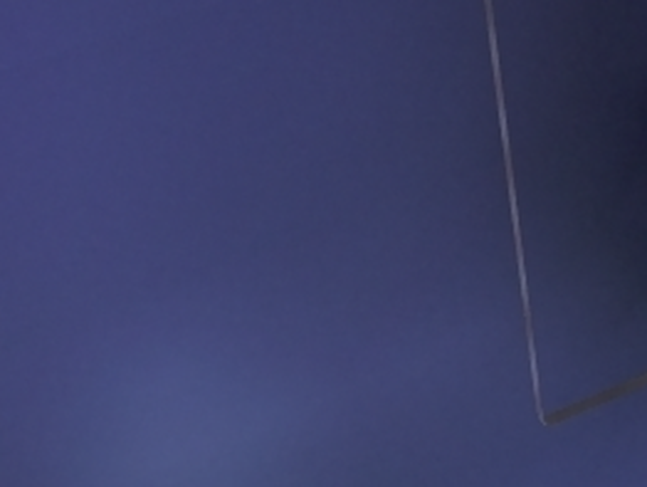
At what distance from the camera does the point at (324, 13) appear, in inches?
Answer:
6.5
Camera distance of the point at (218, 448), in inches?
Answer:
8.0
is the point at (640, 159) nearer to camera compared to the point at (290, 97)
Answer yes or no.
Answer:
No.
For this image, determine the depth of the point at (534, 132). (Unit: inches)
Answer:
7.4
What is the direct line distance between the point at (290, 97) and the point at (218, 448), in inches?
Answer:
2.8
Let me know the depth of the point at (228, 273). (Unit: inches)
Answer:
7.2
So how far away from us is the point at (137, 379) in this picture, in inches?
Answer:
7.4
